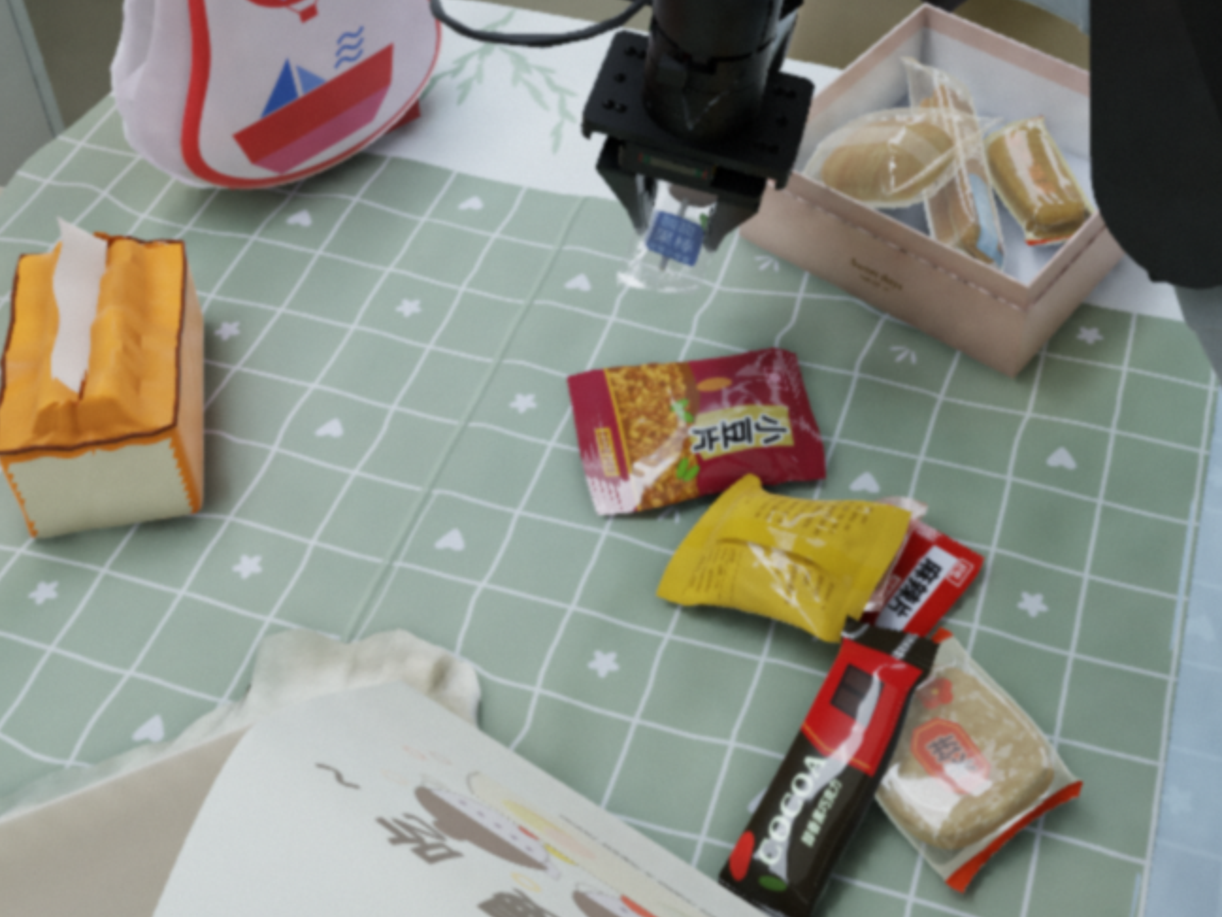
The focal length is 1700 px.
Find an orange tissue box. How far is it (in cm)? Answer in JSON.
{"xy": [78, 410], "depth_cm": 83.0}
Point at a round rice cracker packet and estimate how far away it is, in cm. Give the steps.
Position in the image: (966, 723)
Opposite edges: (888, 815), (1017, 703)
Apparent span = √((1017 - 888)² + (815 - 703)²) = 171 px
Actual span ≈ 7.9 cm
Depth = focal length · actual span / apparent span = 1700 · 7.9 / 171 = 78.5 cm
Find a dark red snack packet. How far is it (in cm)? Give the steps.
Position in the image: (645, 440)
Opposite edges: (579, 446), (810, 406)
Apparent span = √((810 - 579)² + (446 - 406)²) = 234 px
Actual span ≈ 12.9 cm
Depth = focal length · actual span / apparent span = 1700 · 12.9 / 234 = 93.7 cm
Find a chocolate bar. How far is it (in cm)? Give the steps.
Position in the image: (823, 785)
Opposite edges: (788, 749), (875, 792)
Apparent span = √((875 - 788)² + (792 - 749)²) = 97 px
Actual span ≈ 4.3 cm
Depth = focal length · actual span / apparent span = 1700 · 4.3 / 97 = 75.4 cm
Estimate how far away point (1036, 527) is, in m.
0.882
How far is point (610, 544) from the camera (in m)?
0.873
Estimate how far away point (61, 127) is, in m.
2.154
